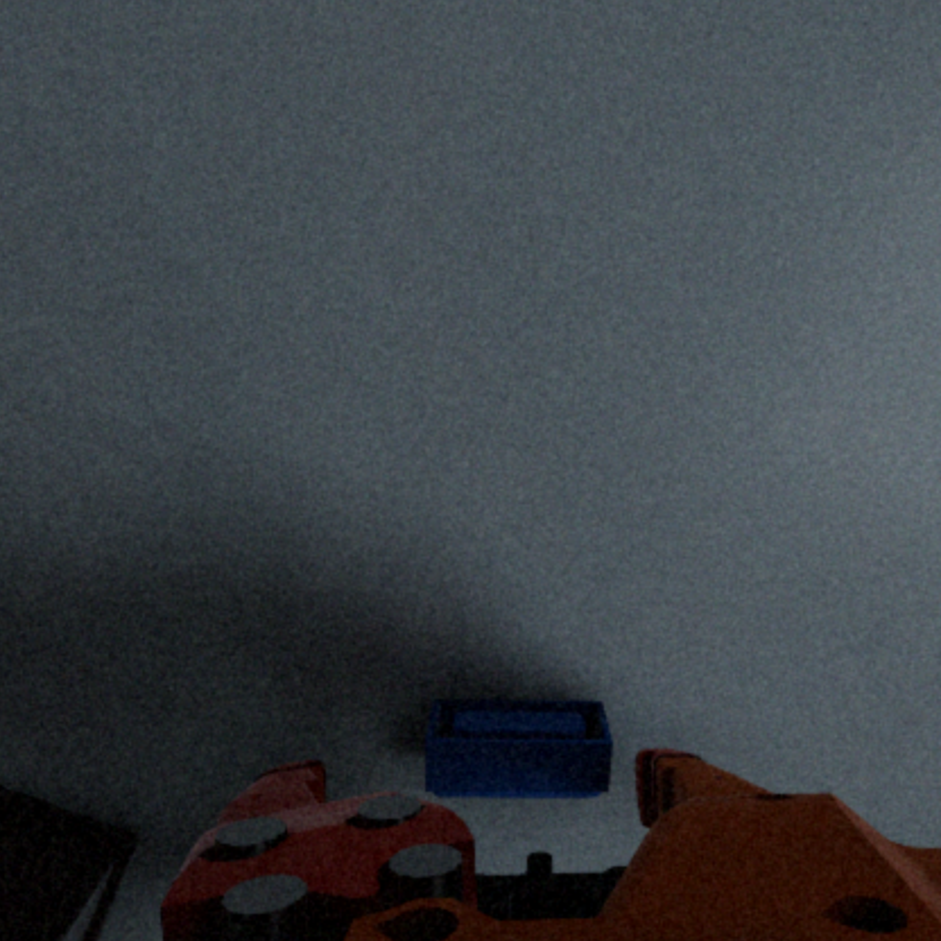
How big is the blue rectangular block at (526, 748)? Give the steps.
Real size ≈ 3.2 cm
Edges: (425, 748), (613, 748)
Apparent size = 613 - 425 = 188 px
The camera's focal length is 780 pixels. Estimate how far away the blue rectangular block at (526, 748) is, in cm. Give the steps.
Distance from the camera = focal length * real size / apparent size = 780 * 3.2 / 188 = 13.3 cm
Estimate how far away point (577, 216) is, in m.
0.126
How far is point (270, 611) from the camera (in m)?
0.140
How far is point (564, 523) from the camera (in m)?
0.140
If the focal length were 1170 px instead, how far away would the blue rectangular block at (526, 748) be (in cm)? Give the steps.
Distance from the camera = focal length * real size / apparent size = 1170 * 3.2 / 188 = 19.9 cm
